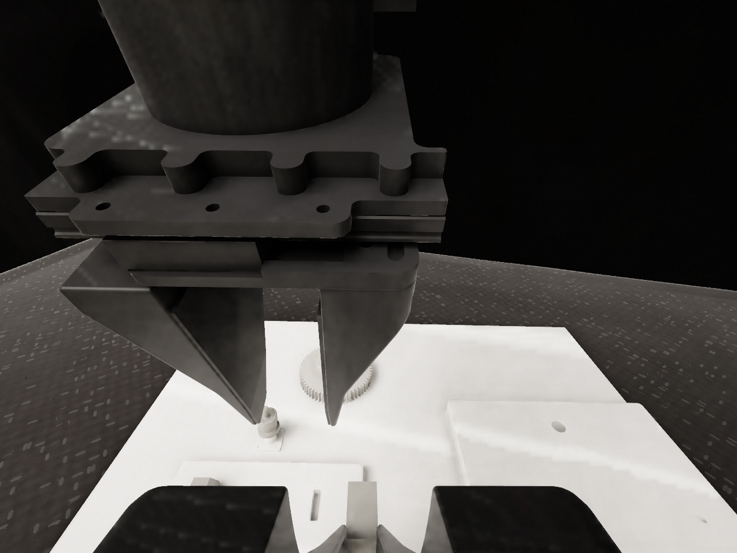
Which is closer: the spot at column 417, row 163, the small grey stepped cylinder located at column 268, row 414?
Answer: spot at column 417, row 163
Give me the range from the camera to the spot at column 350, row 290. Use m. Just the number.
Answer: 0.069
Compute the norm of the vector from the small grey stepped cylinder located at column 268, row 414 to the spot at column 417, row 163. Use m. Just the number.
Answer: 0.211
Seen from the camera, which is farther off, the spot at column 330, row 413 or the spot at column 200, row 167?
Answer: spot at column 330, row 413
Depth to the spot at column 179, row 189, please. Use m. Just the number.
Answer: 0.062
Compute the depth of the spot at column 15, row 349 in camera coordinates. Use m. Just the number.
Answer: 0.320
From where this photo was taken, how far away is the spot at column 182, row 101? Use m. Just the number.
Answer: 0.065
